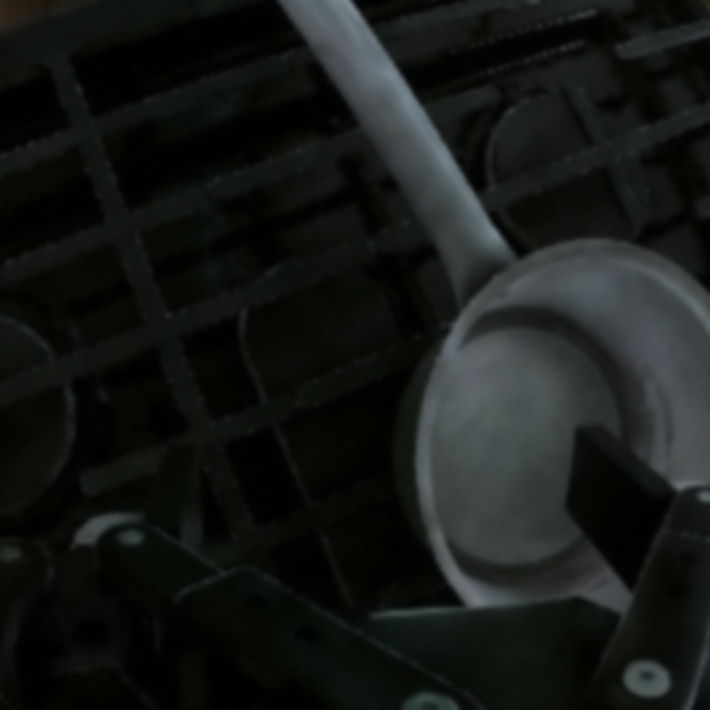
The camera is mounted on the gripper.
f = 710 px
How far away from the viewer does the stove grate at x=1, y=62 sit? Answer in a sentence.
The camera is 29.7 centimetres from the stove grate at x=1, y=62.
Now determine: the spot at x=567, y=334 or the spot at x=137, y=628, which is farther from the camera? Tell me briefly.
Looks like the spot at x=567, y=334.
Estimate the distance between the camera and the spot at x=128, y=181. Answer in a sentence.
I'd estimate 36.0 centimetres.
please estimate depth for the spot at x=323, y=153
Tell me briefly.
Depth: 32.7 centimetres.
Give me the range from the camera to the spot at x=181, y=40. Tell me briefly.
Around 35.3 centimetres.
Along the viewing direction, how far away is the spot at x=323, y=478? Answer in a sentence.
It's about 34.4 centimetres away.
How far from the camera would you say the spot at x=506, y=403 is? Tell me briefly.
About 32.8 centimetres from the camera.
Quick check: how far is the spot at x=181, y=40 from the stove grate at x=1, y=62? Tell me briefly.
Close to 10.1 centimetres.
